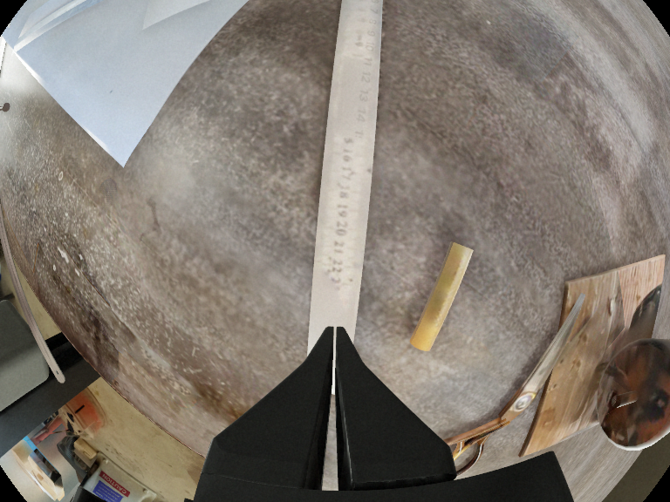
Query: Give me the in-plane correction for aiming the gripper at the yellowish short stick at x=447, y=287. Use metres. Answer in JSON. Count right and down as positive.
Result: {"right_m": 0.060, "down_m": -0.006}
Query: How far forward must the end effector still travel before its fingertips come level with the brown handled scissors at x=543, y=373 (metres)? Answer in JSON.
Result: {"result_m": 0.011}
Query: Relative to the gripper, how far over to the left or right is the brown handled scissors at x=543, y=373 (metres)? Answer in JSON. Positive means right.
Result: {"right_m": 0.155}
